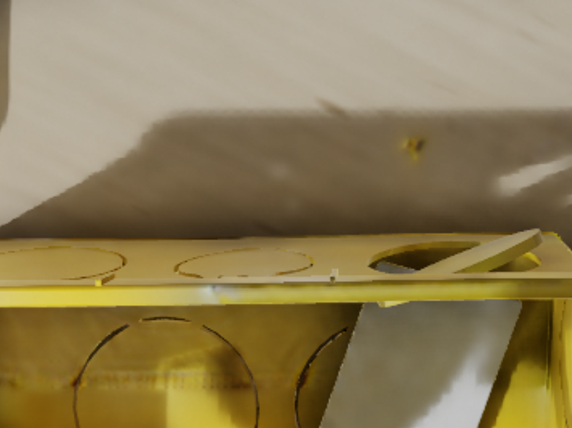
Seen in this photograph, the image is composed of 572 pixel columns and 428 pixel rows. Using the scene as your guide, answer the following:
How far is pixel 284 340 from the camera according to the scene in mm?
155

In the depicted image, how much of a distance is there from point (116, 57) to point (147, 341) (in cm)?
4.8

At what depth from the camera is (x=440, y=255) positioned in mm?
151

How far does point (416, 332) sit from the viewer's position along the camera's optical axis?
0.480ft

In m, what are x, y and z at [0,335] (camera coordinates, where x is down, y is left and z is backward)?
(0.021, 0.048, -0.159)

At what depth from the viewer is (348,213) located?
0.154 m

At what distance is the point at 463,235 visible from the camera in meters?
0.150

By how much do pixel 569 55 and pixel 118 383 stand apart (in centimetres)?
9.4

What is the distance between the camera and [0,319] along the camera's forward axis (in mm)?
159

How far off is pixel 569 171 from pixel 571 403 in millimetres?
40

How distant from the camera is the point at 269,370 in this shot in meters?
0.156

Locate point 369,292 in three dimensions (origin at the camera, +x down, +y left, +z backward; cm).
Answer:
(0.9, -1.0, -10.9)

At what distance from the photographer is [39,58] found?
15.6 cm

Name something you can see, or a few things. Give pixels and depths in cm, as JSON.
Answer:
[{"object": "white blank cover", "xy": [389, 419], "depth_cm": 14.8}]
